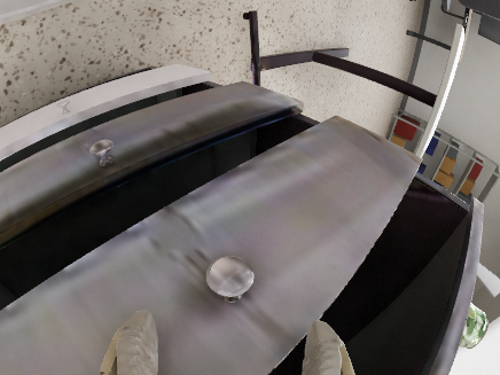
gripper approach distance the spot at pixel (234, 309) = 1 inch
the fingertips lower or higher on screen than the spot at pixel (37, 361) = higher
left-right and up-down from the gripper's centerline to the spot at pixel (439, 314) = right 7 inches / down 2 inches
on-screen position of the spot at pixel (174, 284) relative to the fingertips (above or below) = above
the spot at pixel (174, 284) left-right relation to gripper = left
